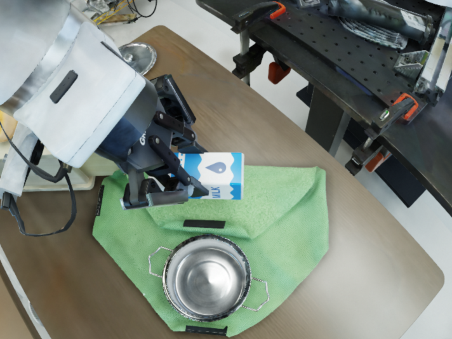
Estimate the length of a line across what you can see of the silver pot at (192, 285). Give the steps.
True size ≈ 9.9 cm
Opposite edges: (198, 234), (217, 320)
Apparent size = √((217 - 198)² + (320 - 234)²) = 88 px
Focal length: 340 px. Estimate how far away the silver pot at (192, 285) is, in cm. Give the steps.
Distance from the camera = focal length × true size / apparent size = 340 × 9.9 / 88 = 38.2 cm
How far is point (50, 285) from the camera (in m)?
0.439
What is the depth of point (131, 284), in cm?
42.2
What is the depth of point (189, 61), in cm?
52.2
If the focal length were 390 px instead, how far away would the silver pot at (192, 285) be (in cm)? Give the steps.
Distance from the camera = focal length × true size / apparent size = 390 × 9.9 / 88 = 43.9 cm
